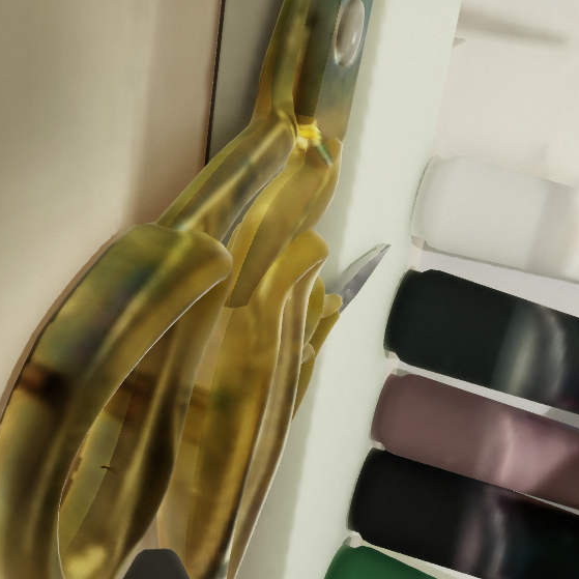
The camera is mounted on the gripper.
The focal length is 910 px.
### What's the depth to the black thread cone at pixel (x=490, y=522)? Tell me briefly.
Estimated at 0.401 m.

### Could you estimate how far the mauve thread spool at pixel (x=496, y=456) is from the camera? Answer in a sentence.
I'd estimate 0.396 m.

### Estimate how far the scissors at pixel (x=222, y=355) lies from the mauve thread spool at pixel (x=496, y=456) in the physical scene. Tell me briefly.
0.253 m

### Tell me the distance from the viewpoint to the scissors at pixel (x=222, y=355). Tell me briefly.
0.170 m from the camera.

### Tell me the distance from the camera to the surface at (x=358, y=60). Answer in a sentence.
I'd say 0.191 m.

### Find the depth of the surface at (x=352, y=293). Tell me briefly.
0.290 m or so.

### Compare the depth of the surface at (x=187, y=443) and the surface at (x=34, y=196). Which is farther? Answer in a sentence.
The surface at (x=187, y=443) is deeper.

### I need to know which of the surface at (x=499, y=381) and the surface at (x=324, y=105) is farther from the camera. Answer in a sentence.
That would be the surface at (x=499, y=381).

